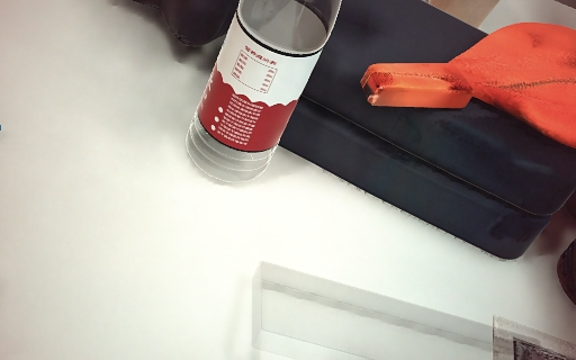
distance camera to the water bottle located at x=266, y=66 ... 0.708 m
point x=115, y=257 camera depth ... 0.700 m
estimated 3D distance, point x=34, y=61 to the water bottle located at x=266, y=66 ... 0.198 m
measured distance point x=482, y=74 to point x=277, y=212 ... 0.184 m
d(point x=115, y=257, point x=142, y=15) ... 0.266 m
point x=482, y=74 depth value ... 0.812 m
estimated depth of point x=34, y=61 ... 0.805 m
